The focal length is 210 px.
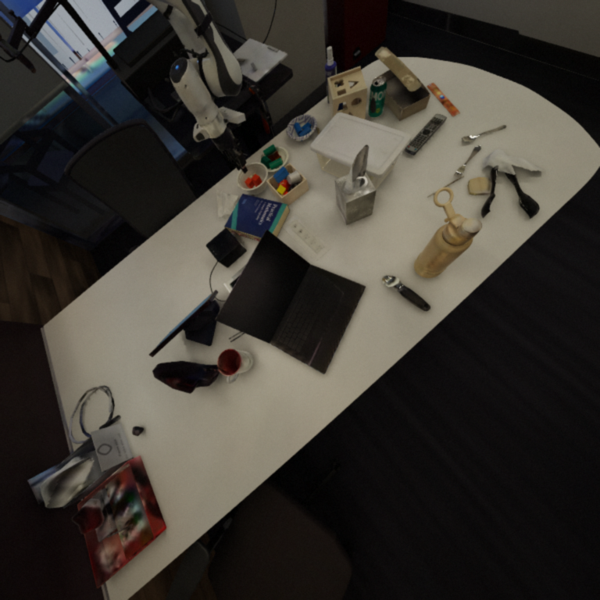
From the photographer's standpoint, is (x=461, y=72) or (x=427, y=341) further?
(x=427, y=341)

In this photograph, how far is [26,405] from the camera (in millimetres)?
832

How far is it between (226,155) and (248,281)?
60.9 cm

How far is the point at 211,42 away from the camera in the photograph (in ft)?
1.88

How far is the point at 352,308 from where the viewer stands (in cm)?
73.4

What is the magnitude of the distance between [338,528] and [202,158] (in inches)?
131.17

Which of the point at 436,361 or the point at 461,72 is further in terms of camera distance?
the point at 436,361

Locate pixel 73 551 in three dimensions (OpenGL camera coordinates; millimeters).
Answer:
(-755, -839, -686)

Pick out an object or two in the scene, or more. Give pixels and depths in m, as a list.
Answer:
- mug [231,367]: 0.749 m
- black laptop [279,291]: 0.756 m
- white power strip [314,240]: 0.854 m
- chair [142,163]: 1.020 m

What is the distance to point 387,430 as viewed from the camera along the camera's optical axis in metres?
1.25

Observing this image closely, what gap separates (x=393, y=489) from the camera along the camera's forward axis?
117.6 cm

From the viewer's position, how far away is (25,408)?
825 millimetres

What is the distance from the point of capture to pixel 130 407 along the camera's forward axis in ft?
2.76

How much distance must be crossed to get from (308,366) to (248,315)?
272 millimetres

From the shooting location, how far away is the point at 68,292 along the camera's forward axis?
1709 millimetres

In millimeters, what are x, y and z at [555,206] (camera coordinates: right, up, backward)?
(853, 311, -688)

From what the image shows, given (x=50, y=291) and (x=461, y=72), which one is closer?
(x=461, y=72)

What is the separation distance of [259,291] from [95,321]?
91.1 centimetres
